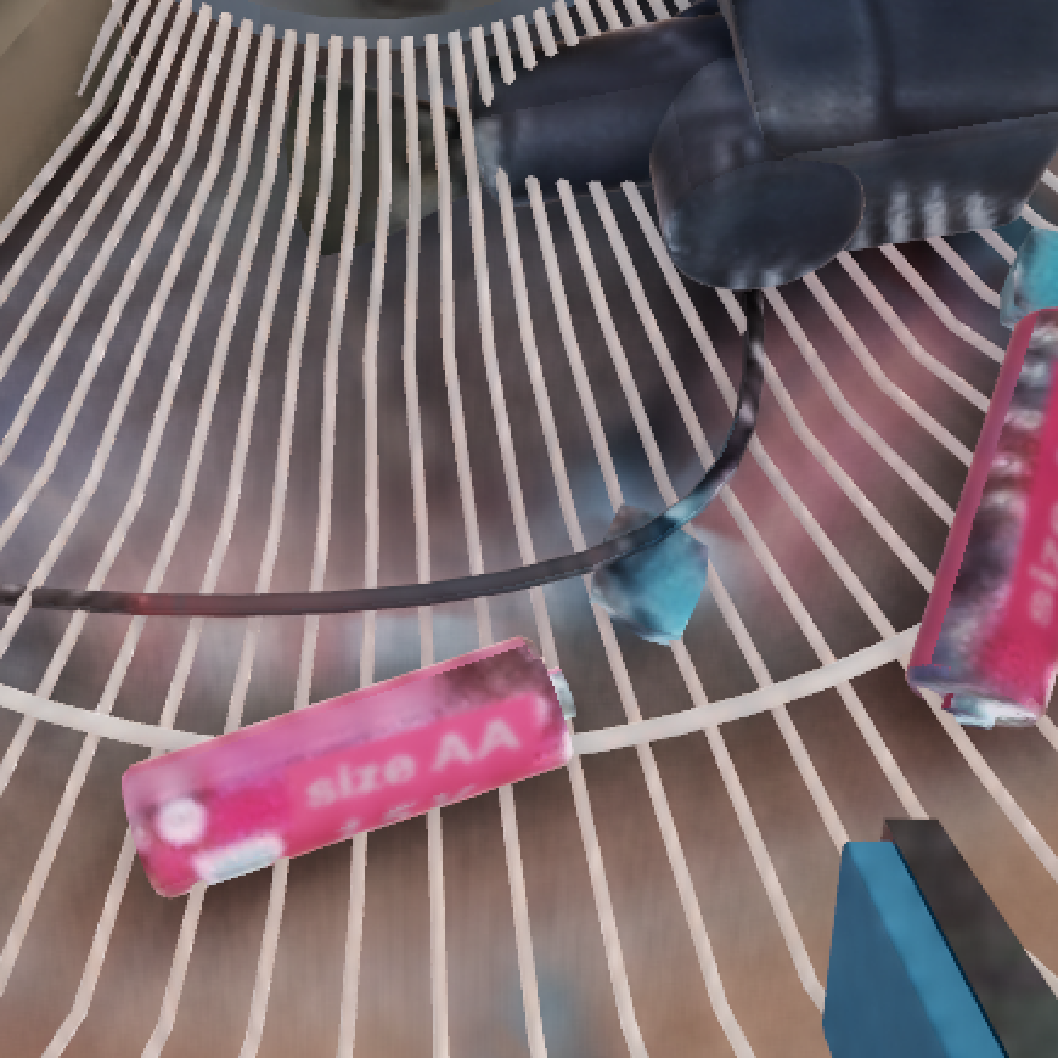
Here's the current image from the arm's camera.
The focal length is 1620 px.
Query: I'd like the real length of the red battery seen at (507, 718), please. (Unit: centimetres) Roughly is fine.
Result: 5 cm
